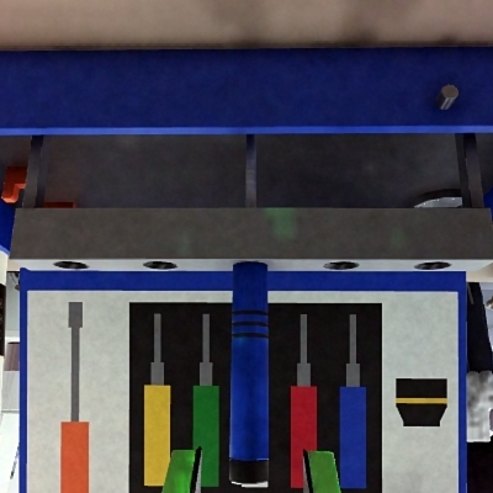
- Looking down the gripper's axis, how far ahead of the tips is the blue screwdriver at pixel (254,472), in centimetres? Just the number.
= 1.5
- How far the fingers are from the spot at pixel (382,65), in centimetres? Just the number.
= 15.4
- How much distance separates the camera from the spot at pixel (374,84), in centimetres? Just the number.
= 19.7
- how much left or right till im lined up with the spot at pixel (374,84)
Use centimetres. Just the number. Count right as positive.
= 4.5
